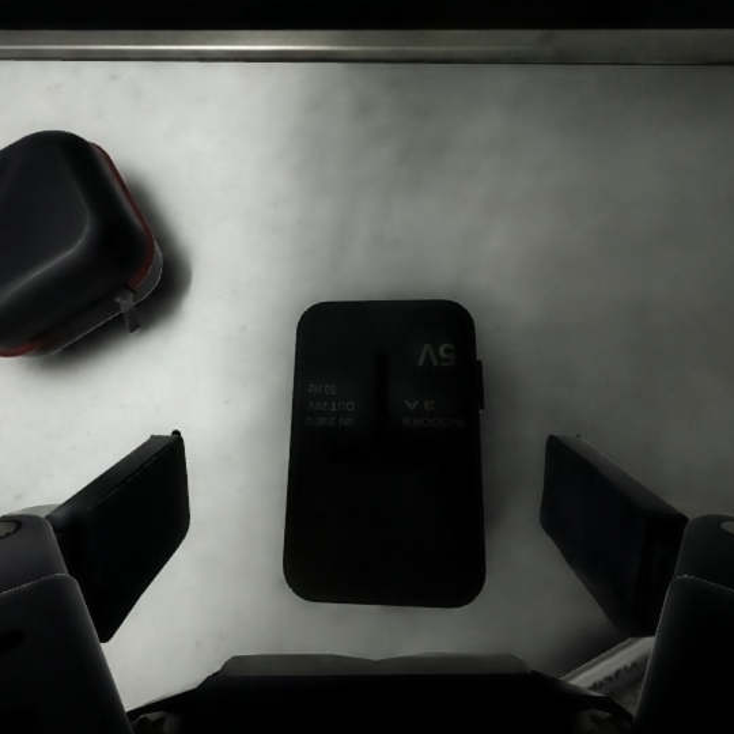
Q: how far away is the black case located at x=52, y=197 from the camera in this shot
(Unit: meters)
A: That's 0.146 m.
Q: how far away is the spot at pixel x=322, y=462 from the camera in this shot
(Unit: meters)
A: That's 0.111 m.
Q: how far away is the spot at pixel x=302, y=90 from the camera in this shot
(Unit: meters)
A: That's 0.191 m.
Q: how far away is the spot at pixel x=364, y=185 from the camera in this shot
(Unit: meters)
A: That's 0.177 m.
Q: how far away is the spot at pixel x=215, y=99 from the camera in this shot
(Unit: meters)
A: That's 0.193 m.
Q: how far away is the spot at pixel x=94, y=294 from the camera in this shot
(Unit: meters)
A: That's 0.149 m.
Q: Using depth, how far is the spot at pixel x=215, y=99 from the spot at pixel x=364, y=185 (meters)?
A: About 0.081 m, straight-line.
